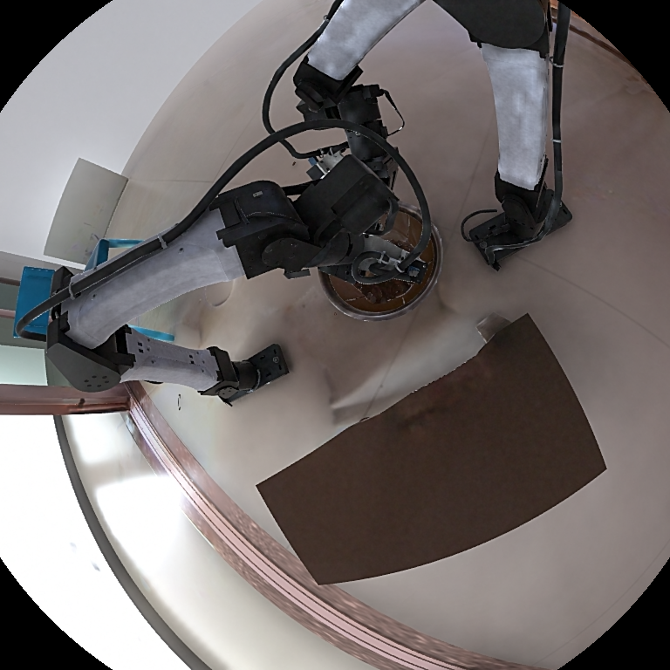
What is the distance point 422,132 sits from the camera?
0.48 m

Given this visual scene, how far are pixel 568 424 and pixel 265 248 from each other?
330mm

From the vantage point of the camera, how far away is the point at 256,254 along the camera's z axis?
0.727 feet

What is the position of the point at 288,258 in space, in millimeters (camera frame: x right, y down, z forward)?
(-42, -68, 239)

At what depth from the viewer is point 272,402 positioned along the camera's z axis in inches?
22.94

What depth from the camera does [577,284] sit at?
0.34 meters

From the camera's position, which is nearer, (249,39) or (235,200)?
(235,200)

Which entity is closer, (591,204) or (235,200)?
(235,200)

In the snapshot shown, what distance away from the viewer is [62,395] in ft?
2.10

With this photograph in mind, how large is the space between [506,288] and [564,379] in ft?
0.77

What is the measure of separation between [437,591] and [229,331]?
2.558 feet

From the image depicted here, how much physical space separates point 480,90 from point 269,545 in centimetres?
125.8

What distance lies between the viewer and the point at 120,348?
272mm

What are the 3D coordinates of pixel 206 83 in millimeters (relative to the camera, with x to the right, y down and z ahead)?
(-812, -1588, 1096)

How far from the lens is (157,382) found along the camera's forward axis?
363 mm

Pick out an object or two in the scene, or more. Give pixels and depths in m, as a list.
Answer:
- wooden stool (518, 406): 0.224 m

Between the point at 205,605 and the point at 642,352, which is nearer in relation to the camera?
the point at 642,352

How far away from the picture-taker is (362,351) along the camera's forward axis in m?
0.50
